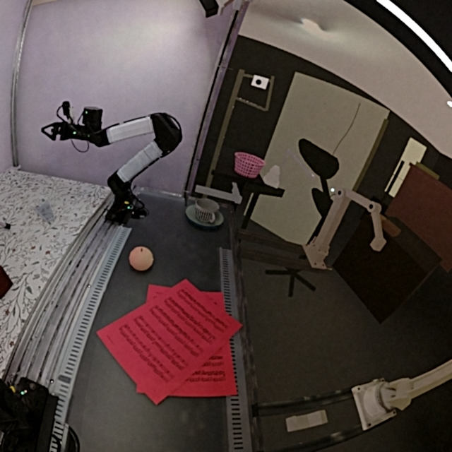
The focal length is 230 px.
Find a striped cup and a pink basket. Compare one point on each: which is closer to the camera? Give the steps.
Striped cup: pixel (212, 207), depth ≈ 93.1 cm
Pink basket: pixel (247, 167), depth ≈ 118.0 cm
Comparison: 93.1 < 118.0
Closer: striped cup
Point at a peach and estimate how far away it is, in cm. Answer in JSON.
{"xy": [139, 260], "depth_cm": 58.6}
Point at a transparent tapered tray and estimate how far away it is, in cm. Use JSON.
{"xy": [42, 211], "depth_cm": 66.5}
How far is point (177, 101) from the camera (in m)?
0.810
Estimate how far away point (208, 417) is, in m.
0.345
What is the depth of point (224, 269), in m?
0.719
